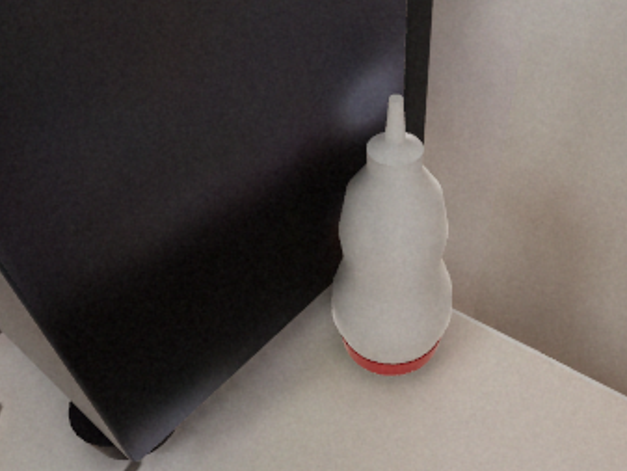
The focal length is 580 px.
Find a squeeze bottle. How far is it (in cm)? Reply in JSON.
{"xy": [391, 246], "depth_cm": 23.1}
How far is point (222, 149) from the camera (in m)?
0.202
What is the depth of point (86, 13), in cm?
14.4
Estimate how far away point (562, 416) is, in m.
0.283
